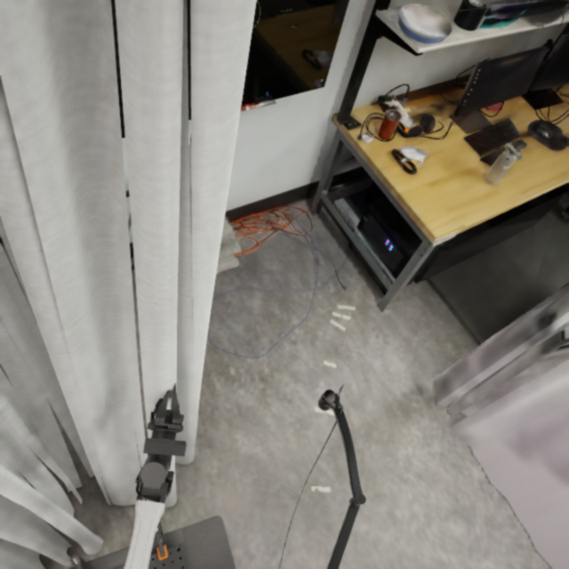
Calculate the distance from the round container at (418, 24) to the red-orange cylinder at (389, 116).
0.55 m

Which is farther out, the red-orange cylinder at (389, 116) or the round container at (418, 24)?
The red-orange cylinder

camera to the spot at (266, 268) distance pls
3.04 m

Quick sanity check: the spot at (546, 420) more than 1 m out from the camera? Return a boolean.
True

